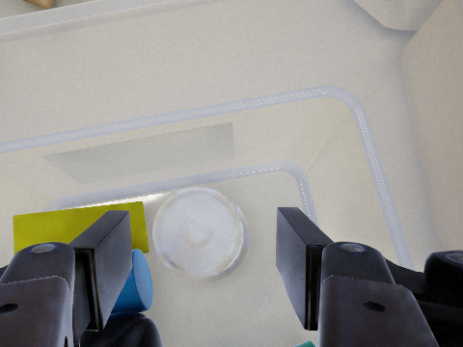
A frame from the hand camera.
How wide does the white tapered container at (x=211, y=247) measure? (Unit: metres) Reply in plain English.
A gripper closing on the white tapered container at (x=211, y=247) needs an opening of about 0.037 metres.
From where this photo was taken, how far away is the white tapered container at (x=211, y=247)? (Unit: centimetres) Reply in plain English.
The white tapered container at (x=211, y=247) lies at roughly 12.9 centimetres from the camera.
